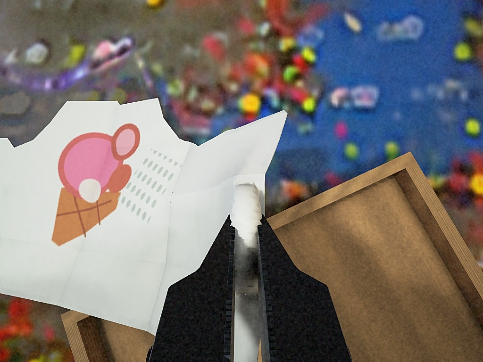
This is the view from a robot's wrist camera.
The Euclidean distance from the gripper fingertips to the wooden tray wall at pixel column 364, row 181 is 107 millimetres.
